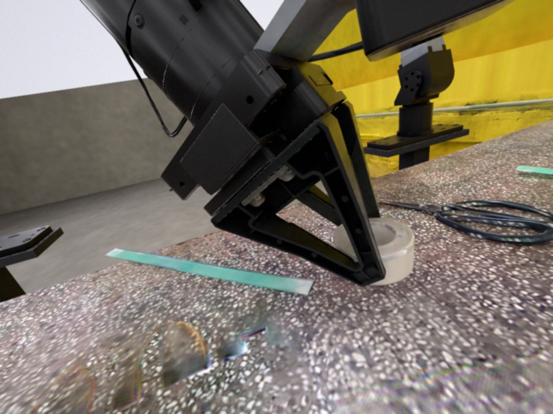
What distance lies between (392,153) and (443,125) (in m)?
0.188

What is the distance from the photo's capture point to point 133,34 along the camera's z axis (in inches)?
4.01

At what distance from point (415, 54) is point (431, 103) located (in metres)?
0.097

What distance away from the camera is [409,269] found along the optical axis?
12.3 cm

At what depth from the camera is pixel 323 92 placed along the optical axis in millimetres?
98

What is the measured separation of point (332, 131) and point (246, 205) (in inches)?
1.84

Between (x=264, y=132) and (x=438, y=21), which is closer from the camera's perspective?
(x=438, y=21)

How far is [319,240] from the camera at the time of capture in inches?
4.86

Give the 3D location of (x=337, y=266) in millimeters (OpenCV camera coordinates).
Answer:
(30, 30, 121)

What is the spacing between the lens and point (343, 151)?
0.290 feet

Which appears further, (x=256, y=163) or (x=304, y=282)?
(x=304, y=282)

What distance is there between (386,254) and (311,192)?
6.1cm

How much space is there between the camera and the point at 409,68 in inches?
17.97

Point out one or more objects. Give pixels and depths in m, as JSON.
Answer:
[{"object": "teal green strip", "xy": [250, 277], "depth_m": 0.221}, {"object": "black scissors", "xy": [501, 216], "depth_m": 0.233}]

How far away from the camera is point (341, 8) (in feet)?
0.338

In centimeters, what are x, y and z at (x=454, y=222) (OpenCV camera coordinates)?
(17.1, 1.5, 23.3)

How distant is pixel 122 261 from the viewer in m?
1.642

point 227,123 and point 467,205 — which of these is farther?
point 467,205
